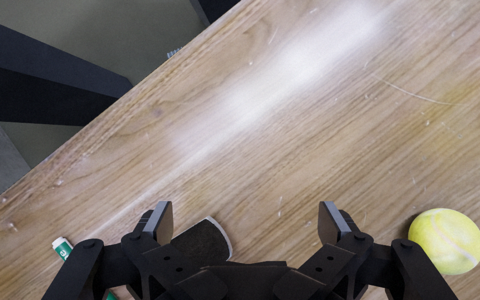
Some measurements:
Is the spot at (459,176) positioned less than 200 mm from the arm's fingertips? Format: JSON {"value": false}
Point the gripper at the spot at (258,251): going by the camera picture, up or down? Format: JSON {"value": "down"}
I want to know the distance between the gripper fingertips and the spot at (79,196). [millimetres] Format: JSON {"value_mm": 291}
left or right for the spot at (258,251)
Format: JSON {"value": "right"}
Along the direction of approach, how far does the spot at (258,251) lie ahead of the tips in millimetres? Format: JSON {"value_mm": 163}
